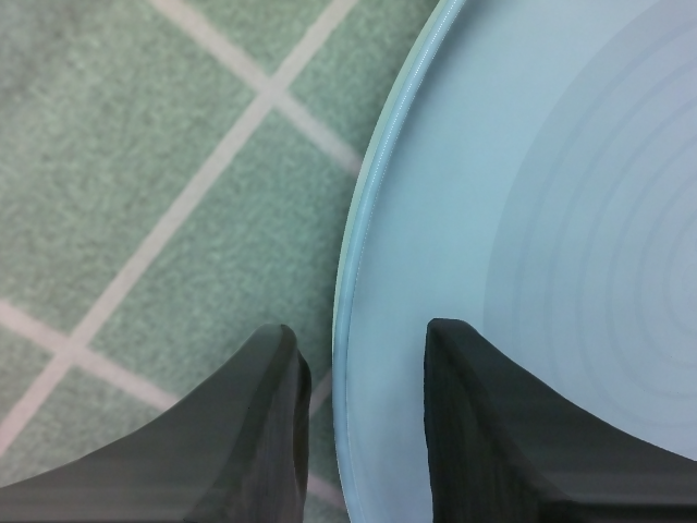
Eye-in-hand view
Give an estimate of the distance between pixel <357, 299> and pixel <640, 254>. Report lengths in mm. Number only.
Answer: 58
Find the distance between pixel <490, 209> and the camera. Report lengths in mm. Number only.
Answer: 139
Distance between pixel <490, 209> and pixel <523, 123> please
Report lengths in mm. Number only.
Answer: 15
How far is pixel <523, 123> from me, looking through this camera, in mm? Number only.
Answer: 136
